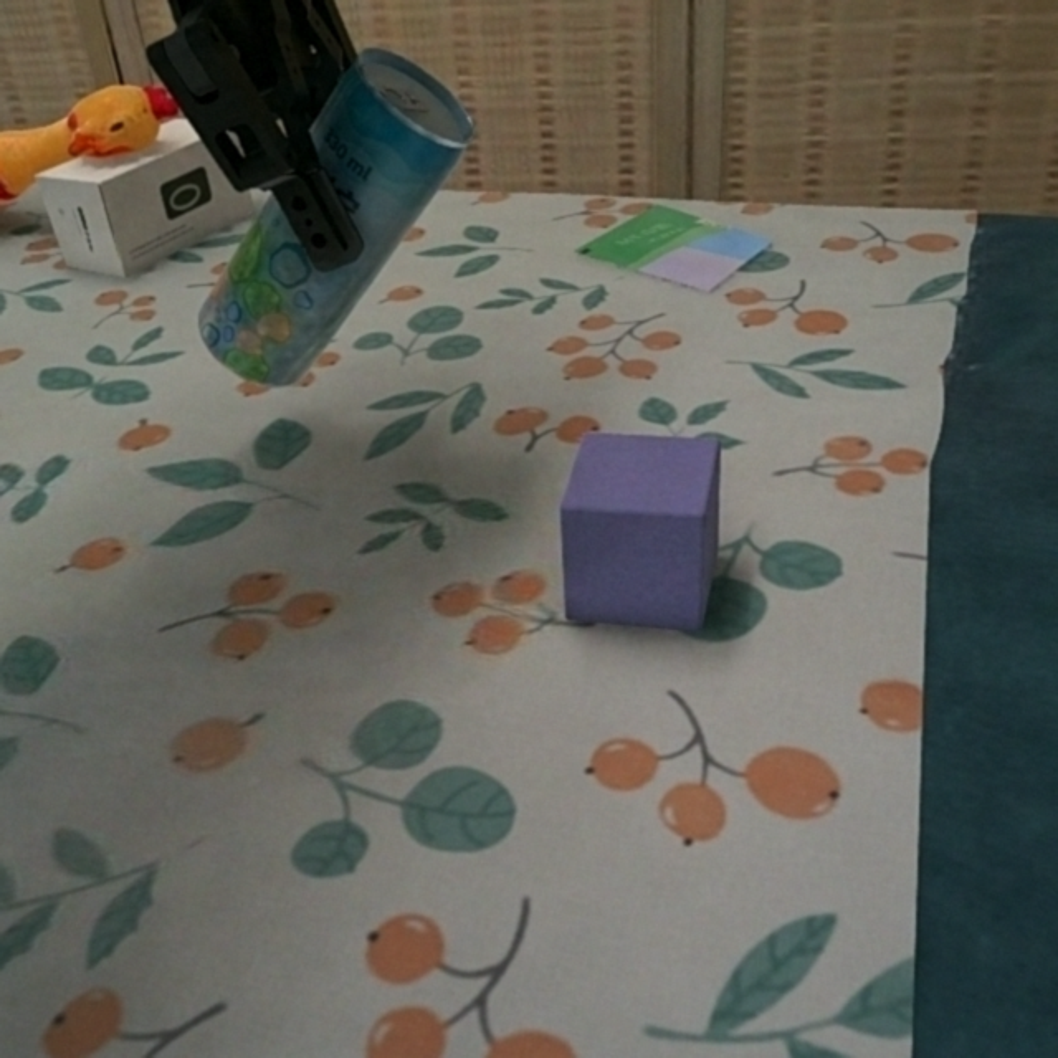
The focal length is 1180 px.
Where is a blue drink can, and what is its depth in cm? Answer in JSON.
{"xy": [359, 133], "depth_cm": 45.4}
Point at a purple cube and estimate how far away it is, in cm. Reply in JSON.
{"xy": [655, 524], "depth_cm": 40.4}
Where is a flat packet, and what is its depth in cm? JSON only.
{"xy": [711, 243], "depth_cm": 72.3}
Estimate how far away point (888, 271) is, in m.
0.680
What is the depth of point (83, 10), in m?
1.001
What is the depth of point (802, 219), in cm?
75.8
